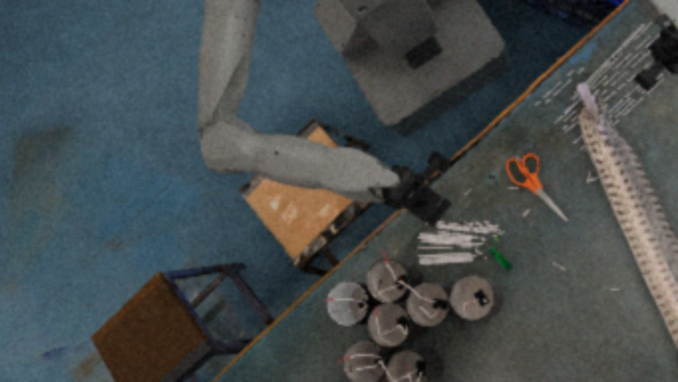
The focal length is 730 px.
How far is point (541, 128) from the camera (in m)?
1.748
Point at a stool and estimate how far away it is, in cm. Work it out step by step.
Pixel: (128, 345)
Endpoints: (140, 288), (208, 361)
Apparent size = √((208 − 140)² + (361 − 288)²) = 100 px
Actual size ≈ 30.7 cm
Depth = focal length × actual size ÷ apparent size = 730 × 30.7 ÷ 100 = 224.1 cm
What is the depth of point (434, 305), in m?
1.695
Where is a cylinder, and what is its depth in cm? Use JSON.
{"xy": [388, 273], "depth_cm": 175.7}
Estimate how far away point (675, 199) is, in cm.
163.8
